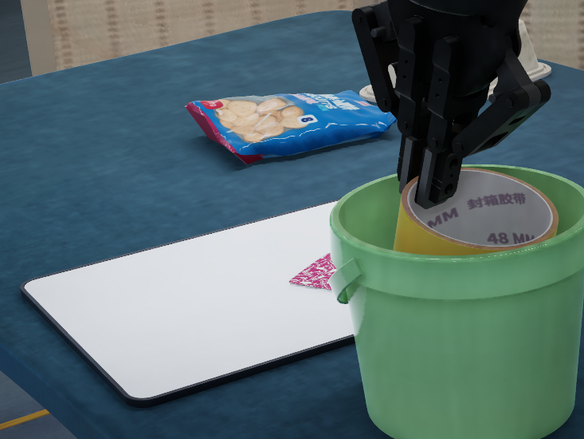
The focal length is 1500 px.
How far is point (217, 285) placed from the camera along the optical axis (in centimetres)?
103.8

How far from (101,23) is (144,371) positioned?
1.19 meters

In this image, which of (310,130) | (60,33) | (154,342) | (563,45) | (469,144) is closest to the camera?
(469,144)

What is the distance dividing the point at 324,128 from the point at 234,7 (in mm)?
815

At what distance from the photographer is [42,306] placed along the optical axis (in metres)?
1.03

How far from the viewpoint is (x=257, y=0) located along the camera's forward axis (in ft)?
6.84

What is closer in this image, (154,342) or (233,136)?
(154,342)

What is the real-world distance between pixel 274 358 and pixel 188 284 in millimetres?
141

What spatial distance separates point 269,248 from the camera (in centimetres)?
109.3

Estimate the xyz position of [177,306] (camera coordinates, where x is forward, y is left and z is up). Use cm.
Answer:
(101.1, 7.7, -5.8)

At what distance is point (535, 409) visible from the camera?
2.643 feet

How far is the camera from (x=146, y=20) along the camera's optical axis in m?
2.06

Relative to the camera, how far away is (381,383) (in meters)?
0.82

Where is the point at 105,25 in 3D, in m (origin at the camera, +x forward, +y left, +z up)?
(2.045, 0.255, 0.264)

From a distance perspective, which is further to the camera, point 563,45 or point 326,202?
point 563,45

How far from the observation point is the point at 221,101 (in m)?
1.35

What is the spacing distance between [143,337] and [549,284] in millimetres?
307
